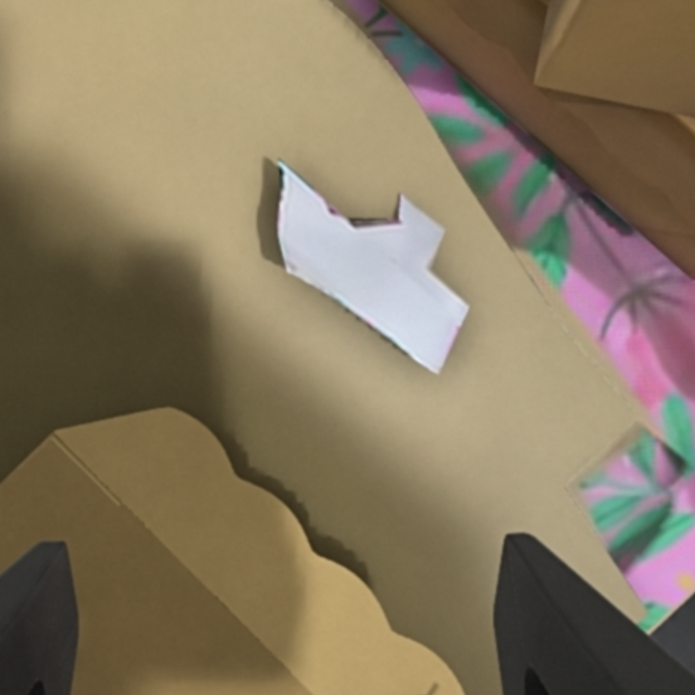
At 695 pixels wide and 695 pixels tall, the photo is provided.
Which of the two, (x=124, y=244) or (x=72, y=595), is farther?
(x=124, y=244)

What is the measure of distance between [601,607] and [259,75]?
23.5 cm

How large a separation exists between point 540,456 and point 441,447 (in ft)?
0.096

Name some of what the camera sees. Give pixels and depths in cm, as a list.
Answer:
- white torn paper scrap (343,265): 26.3 cm

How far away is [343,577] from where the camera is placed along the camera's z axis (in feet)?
0.715

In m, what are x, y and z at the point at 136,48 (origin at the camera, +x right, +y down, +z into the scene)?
(-0.065, -0.093, 0.290)

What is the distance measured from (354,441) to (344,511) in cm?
2.1

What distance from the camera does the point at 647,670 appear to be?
7.5cm

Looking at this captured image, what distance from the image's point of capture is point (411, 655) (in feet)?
0.703

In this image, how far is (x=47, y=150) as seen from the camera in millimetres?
286

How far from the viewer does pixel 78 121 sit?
28.7cm

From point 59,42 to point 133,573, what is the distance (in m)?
0.174

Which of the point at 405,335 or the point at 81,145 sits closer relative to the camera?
the point at 405,335

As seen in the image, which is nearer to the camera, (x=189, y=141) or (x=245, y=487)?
(x=245, y=487)

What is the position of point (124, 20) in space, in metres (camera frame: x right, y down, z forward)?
(-0.069, -0.102, 0.291)

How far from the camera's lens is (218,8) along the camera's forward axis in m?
0.292

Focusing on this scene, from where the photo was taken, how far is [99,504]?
0.203 meters

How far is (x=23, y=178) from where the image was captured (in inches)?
11.23
